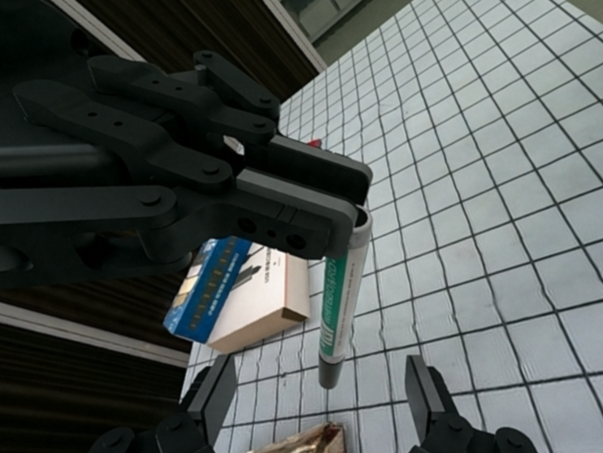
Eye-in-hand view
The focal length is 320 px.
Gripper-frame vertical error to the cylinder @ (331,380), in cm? Down by 3.2 cm.
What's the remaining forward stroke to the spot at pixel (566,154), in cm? 18.3 cm.
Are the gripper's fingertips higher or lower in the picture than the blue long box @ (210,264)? Lower.
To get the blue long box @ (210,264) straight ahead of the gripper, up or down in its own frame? Down.
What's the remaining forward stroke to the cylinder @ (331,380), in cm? 2.4 cm.
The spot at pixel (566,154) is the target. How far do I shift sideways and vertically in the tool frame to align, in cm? Right by 23.4 cm, then up by 9.7 cm.
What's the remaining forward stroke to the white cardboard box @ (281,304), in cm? 21.3 cm.
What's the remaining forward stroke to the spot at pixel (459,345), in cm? 10.9 cm.
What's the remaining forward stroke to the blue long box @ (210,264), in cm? 29.6 cm.
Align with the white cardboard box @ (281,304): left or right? Left.
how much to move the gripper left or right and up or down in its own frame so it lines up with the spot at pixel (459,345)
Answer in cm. Right by 12.0 cm, then down by 6.6 cm.
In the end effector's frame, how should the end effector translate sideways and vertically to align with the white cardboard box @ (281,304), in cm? Left by 5.8 cm, then down by 8.2 cm.
